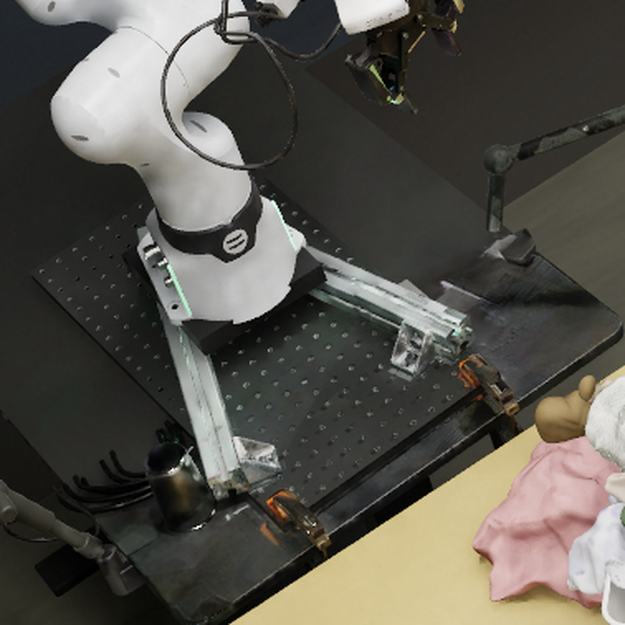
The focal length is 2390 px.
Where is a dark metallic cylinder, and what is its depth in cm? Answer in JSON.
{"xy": [189, 508], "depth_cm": 264.5}
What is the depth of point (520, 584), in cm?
247.4
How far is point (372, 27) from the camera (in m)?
2.258
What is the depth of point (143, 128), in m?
2.528
